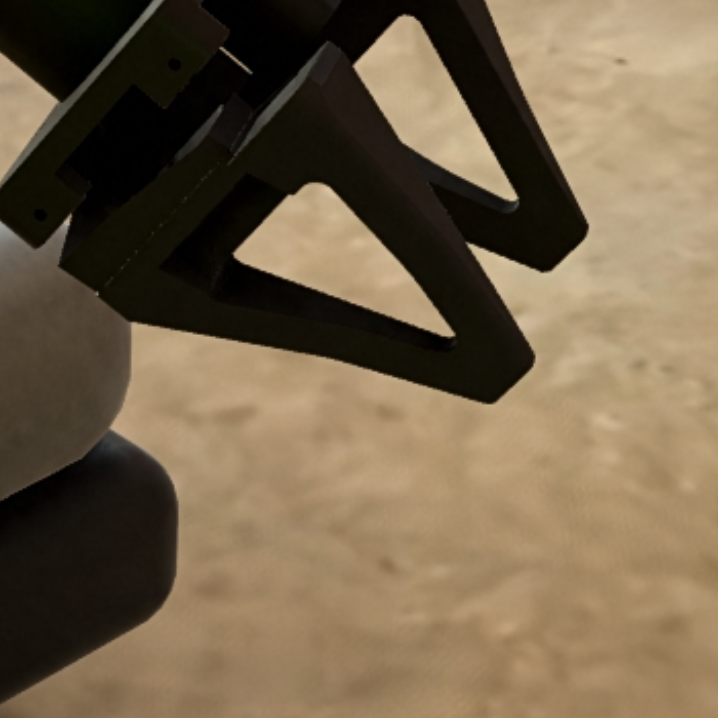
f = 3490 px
Could you tell me how far apart point (577, 226) and point (91, 148) really are, in centimetres? 10.2 cm.
Which one's nearer, point (91, 148) or point (31, 474)? Point (91, 148).
Find the depth of point (25, 503). Report lengths in centimetres. 111.7 cm.
